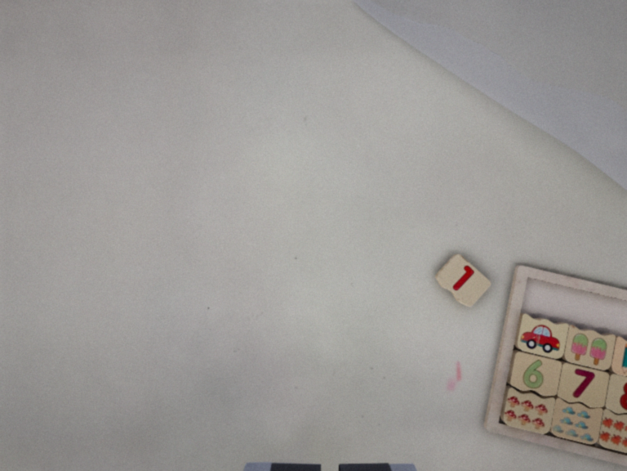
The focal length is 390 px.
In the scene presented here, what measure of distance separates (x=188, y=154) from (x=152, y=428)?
0.222 meters

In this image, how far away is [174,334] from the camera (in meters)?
0.315

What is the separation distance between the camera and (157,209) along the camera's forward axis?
1.061 feet

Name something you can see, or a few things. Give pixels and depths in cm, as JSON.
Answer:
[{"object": "picture tile", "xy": [599, 352], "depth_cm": 29.6}, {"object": "number tile", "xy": [575, 377], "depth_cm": 29.5}]

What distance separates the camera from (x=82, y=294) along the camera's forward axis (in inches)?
12.57

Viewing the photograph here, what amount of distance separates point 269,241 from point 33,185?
20.5cm

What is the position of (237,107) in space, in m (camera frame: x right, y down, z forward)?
(-0.064, -0.108, 0.328)

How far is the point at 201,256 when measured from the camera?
31.9 centimetres

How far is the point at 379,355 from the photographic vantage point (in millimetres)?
309

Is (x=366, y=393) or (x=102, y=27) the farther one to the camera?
(x=102, y=27)

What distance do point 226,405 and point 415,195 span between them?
0.227m

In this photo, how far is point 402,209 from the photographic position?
0.318 metres

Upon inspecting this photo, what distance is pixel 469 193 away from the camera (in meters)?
0.318

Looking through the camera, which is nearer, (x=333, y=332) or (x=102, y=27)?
(x=333, y=332)

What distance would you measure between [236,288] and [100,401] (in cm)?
14.1

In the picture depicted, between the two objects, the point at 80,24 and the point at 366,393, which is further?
the point at 80,24

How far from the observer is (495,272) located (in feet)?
1.023

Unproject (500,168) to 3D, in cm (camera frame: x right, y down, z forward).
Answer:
(15.3, -5.4, 31.8)
